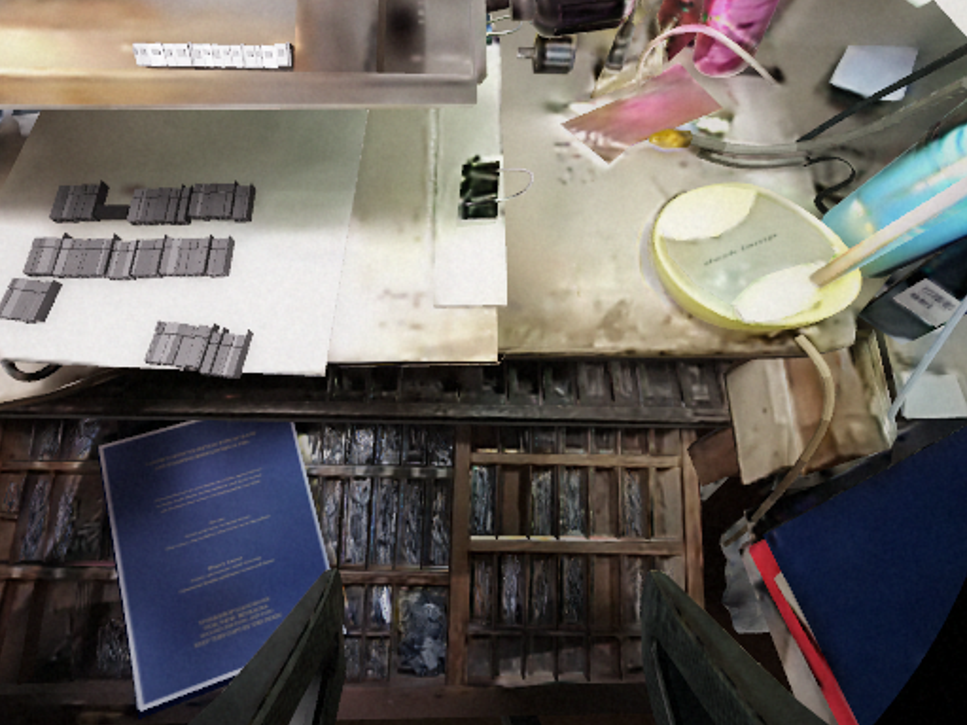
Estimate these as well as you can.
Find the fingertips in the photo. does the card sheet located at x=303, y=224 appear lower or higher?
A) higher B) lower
A) higher
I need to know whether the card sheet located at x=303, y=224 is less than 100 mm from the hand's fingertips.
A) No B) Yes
A) No
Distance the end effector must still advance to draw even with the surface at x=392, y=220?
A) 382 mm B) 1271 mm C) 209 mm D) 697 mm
C) 209 mm
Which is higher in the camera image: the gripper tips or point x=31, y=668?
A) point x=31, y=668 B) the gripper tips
B) the gripper tips
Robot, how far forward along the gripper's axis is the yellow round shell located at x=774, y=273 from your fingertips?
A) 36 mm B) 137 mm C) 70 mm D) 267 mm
D) 267 mm
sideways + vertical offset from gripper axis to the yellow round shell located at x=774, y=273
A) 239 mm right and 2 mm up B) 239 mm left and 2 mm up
A) 239 mm right and 2 mm up
